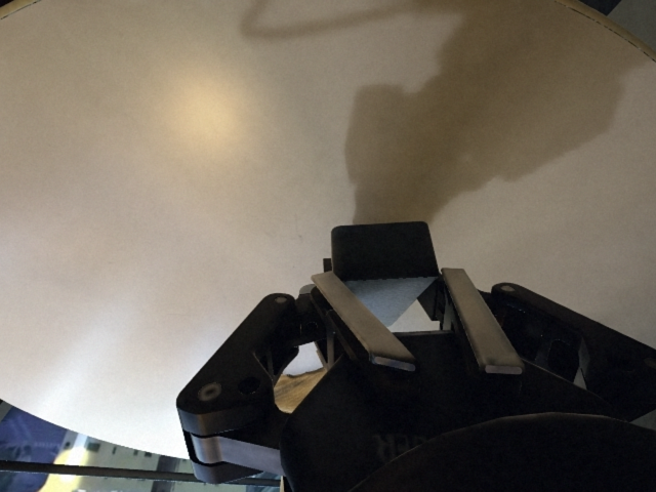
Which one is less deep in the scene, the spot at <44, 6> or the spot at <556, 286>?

the spot at <44, 6>

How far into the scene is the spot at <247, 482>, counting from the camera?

about 151.8 cm

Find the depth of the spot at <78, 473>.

about 125.6 cm

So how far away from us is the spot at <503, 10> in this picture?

about 13.6 cm

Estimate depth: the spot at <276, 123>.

about 16.8 cm

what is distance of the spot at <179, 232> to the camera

about 21.9 cm

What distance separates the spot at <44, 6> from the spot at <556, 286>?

about 40.9 cm

